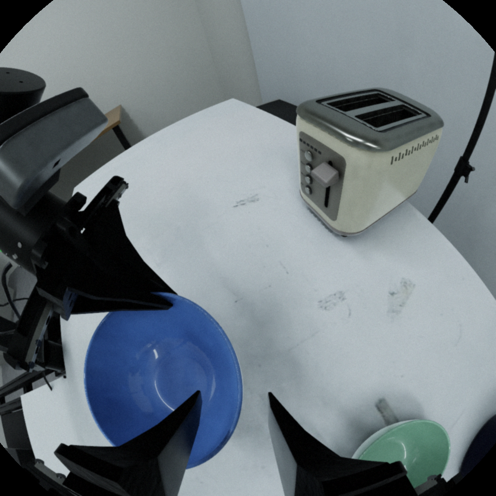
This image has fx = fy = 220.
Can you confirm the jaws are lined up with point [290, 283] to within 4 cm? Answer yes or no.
no
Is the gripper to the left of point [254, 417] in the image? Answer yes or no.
yes
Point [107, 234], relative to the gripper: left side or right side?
left
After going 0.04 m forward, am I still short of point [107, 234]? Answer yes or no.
no
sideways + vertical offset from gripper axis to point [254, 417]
right: 1.6 cm; down: 13.4 cm
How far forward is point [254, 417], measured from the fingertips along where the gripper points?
9.6 cm
